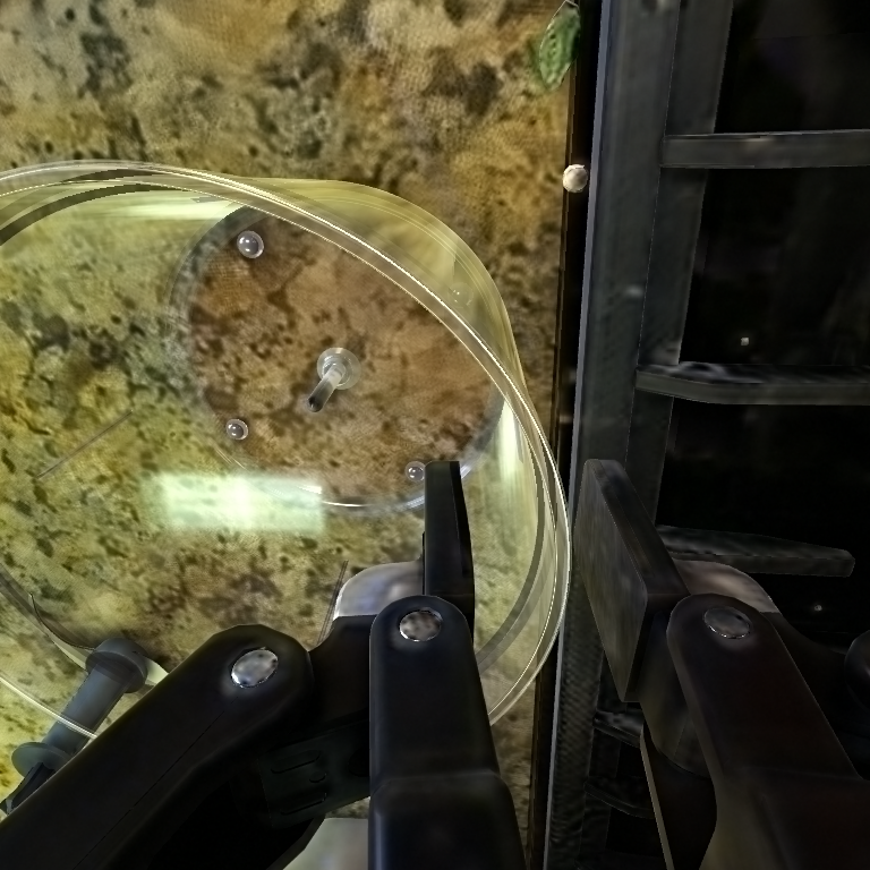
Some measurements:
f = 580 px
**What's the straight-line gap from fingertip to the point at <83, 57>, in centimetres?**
Around 17.7 centimetres.

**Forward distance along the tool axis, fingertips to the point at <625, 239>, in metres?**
Around 0.062 metres.

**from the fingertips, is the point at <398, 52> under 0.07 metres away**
No.

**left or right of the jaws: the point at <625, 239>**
Right.

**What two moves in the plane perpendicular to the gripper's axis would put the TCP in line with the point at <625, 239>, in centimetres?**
Right 3.3 centimetres and up 3.9 centimetres.

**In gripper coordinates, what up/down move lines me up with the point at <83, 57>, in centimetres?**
Up 8.3 centimetres.

